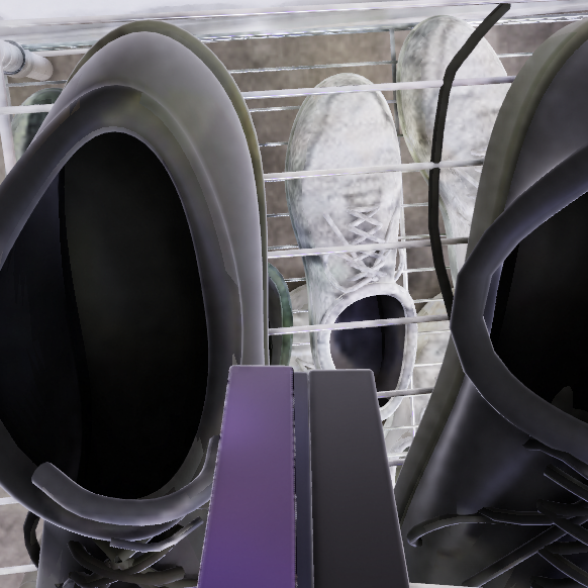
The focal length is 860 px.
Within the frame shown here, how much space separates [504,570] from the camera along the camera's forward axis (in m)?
0.276

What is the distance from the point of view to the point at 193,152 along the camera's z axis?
232 mm

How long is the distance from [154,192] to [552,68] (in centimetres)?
14.2

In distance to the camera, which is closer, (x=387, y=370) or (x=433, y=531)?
(x=433, y=531)

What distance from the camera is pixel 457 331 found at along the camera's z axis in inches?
10.71

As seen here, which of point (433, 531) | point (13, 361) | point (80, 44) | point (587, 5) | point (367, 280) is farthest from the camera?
point (587, 5)

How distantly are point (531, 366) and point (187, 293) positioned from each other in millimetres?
127

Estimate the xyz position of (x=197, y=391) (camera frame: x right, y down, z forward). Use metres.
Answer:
(-0.034, 0.034, 0.301)

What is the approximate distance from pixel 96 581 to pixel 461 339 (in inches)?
5.16

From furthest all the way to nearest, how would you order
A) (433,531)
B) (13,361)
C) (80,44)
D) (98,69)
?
(80,44) → (433,531) → (13,361) → (98,69)

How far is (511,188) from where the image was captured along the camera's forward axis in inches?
11.79

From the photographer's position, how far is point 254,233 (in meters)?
0.278

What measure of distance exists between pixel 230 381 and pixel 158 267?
226mm

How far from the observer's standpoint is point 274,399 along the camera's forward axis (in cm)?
6.7

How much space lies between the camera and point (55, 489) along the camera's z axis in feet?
0.764

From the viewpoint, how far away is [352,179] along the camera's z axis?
0.695 metres

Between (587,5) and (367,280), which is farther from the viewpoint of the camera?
(587,5)

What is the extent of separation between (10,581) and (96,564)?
0.799 meters

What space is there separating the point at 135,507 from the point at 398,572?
0.191m

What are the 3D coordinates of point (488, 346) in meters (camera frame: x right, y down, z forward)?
(0.061, 0.016, 0.268)

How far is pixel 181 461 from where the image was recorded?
12.05 inches

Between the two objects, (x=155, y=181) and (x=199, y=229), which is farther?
(x=155, y=181)

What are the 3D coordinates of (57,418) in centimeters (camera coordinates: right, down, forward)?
(-7.5, 4.0, 27.3)
